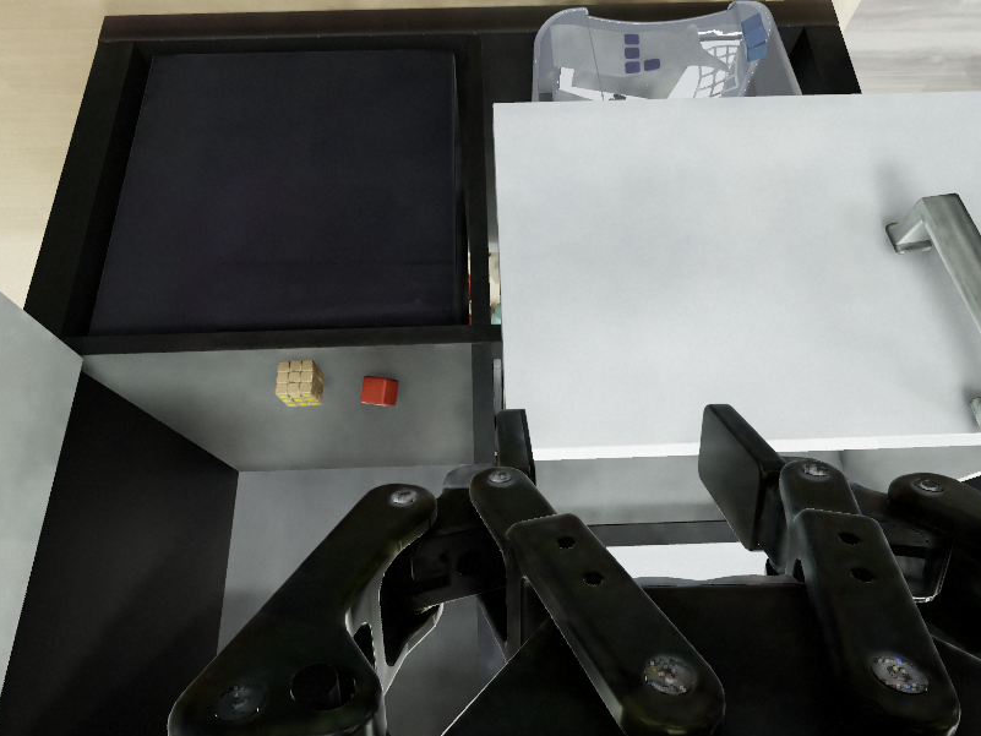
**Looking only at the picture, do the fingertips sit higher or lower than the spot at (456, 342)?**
lower

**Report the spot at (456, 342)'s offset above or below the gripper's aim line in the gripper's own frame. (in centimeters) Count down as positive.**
+7.0

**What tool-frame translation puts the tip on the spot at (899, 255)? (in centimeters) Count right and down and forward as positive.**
(+13.3, -3.4, +9.8)

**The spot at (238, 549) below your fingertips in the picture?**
yes

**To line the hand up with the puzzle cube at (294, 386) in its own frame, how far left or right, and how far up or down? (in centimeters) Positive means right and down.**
(-19.8, +10.7)

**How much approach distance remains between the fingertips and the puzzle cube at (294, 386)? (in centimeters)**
33.6

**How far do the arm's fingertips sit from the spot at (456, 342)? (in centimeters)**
35.1

